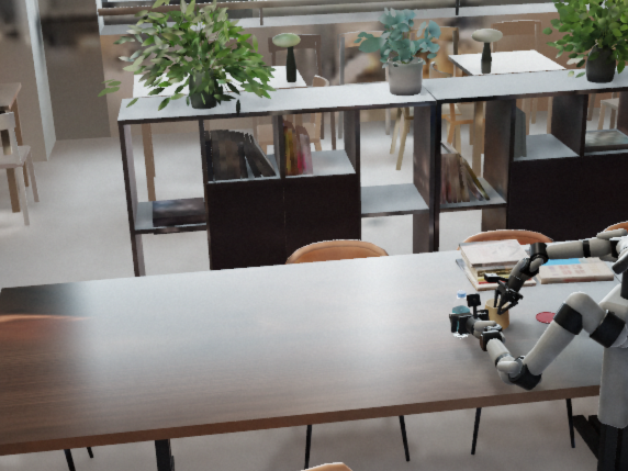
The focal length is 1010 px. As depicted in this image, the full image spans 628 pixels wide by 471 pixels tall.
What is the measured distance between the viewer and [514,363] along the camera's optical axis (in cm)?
299.8

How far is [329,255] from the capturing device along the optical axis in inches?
169.89

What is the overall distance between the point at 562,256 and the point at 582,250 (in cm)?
6.9

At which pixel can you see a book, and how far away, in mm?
(513, 248), 4083 mm

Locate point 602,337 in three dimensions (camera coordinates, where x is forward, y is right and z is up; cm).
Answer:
(288.8, 82.3, -29.2)

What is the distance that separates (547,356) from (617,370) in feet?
0.812

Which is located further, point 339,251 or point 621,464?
point 339,251

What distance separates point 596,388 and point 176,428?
4.399 ft

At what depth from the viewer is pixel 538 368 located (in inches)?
116.85

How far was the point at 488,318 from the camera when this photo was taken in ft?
11.375

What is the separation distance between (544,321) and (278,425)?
3.645ft

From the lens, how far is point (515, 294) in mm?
3548

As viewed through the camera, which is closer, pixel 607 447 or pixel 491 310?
pixel 491 310

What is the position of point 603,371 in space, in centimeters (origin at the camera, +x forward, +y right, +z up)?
(306.0, 87.5, -41.2)

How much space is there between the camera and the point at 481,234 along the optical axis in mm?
4362

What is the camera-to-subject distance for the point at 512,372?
300.4 centimetres

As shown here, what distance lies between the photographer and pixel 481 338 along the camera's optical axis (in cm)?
328.5

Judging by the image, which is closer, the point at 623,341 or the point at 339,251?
the point at 623,341
